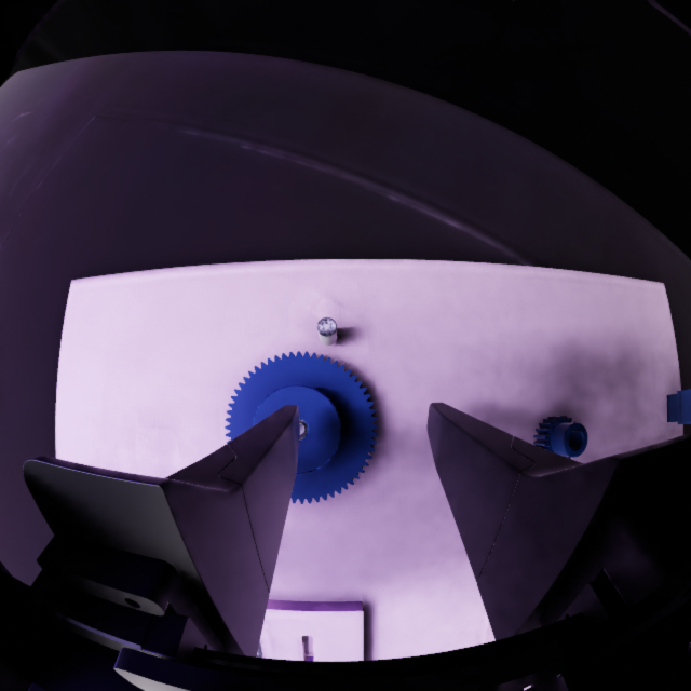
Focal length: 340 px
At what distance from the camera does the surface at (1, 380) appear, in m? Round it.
0.15 m
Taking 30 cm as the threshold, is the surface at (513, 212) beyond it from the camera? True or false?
False
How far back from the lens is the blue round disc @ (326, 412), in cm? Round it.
12 cm
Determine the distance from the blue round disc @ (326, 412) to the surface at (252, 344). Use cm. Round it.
5 cm
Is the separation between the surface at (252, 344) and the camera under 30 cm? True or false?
True
